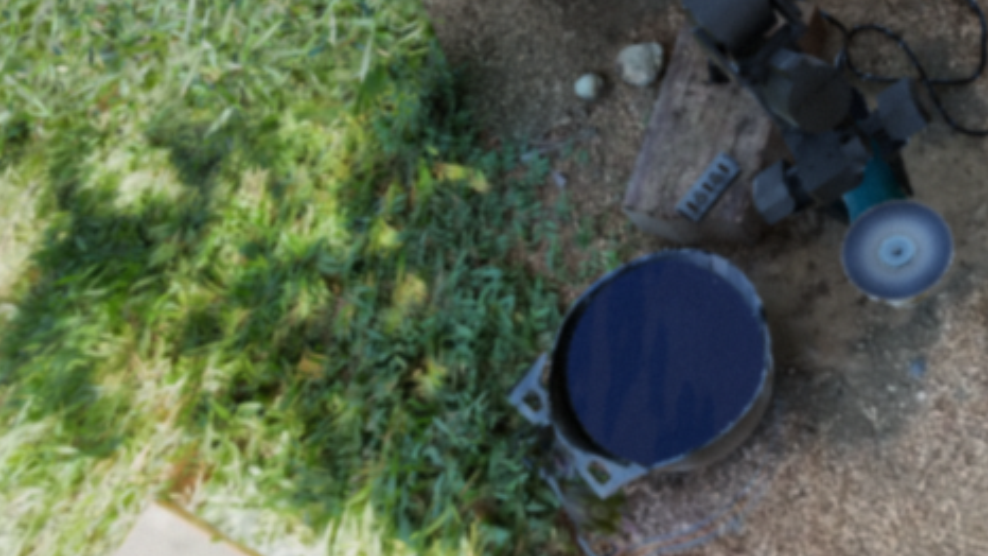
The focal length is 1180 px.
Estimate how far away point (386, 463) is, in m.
1.311
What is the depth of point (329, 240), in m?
1.450
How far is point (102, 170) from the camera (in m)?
1.539
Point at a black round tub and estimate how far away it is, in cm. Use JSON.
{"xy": [666, 372], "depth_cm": 121.7}
